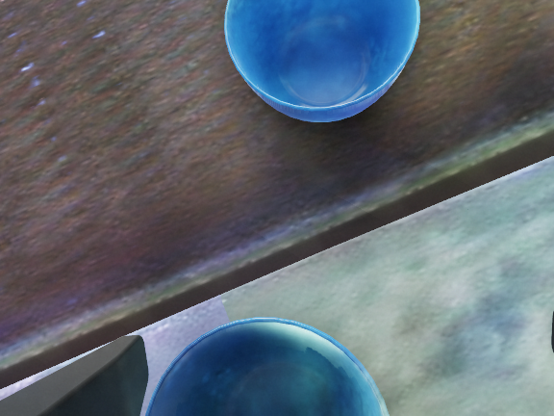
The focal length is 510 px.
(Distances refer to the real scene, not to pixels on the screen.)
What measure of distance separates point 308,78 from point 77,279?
0.167m

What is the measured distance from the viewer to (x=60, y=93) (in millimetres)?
296

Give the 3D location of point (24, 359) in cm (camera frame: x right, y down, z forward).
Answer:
(-13.5, 8.1, 27.2)

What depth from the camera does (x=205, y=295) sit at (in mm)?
266

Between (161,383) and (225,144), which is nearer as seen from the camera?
(161,383)

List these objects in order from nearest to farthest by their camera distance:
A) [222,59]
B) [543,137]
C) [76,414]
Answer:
1. [76,414]
2. [543,137]
3. [222,59]

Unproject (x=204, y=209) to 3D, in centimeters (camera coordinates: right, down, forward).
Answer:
(-3.9, 0.1, 27.4)

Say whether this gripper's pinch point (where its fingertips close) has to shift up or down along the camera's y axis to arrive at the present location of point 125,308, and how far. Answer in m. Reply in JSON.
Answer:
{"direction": "down", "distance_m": 0.024}

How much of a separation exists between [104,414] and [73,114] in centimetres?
24.2

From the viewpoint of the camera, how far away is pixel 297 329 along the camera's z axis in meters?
0.199

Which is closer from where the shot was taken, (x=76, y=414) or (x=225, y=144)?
(x=76, y=414)

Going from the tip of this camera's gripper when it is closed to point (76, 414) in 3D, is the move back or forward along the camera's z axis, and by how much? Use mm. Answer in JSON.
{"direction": "back", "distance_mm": 30}

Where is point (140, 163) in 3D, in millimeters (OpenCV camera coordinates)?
(-76, -25, 283)

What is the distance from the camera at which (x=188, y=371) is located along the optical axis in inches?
7.83

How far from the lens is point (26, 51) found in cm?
30.4

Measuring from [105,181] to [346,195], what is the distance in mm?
134

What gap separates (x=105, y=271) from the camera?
275 mm

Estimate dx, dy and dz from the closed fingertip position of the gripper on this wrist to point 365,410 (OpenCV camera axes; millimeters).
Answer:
(20, 51, 93)

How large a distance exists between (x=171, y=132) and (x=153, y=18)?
0.071 m

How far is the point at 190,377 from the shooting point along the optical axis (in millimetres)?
204

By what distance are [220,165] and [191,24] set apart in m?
0.086

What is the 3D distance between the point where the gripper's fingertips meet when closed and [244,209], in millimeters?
169

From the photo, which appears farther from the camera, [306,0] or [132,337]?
[306,0]

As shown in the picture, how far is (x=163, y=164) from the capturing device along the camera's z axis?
0.281m

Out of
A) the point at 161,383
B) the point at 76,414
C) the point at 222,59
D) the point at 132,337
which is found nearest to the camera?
the point at 76,414

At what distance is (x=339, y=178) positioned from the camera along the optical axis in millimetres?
268

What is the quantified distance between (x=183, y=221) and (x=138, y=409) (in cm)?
17.8
